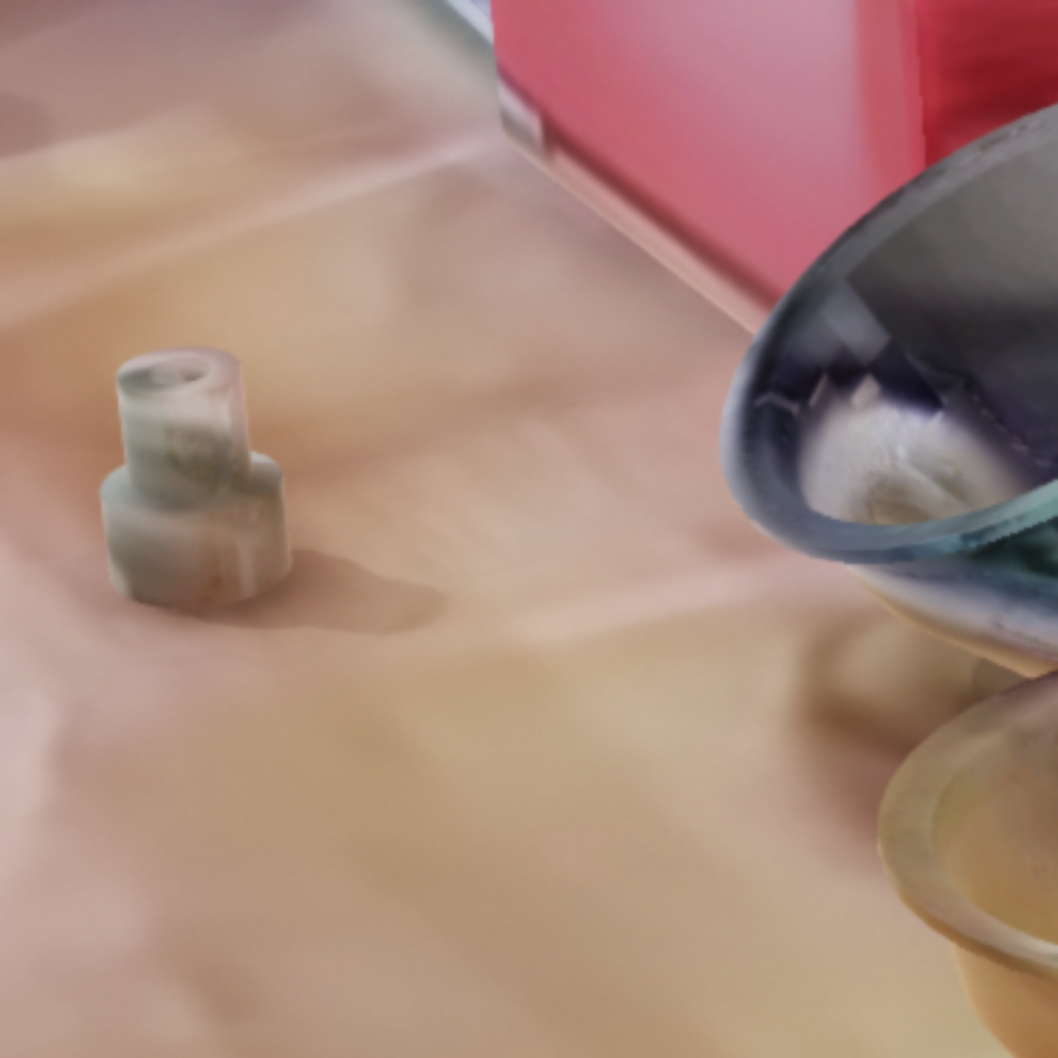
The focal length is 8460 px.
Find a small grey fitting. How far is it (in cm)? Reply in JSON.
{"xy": [187, 461], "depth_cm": 102.1}
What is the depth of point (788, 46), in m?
1.055
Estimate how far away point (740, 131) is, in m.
1.077
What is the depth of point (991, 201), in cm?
101.0
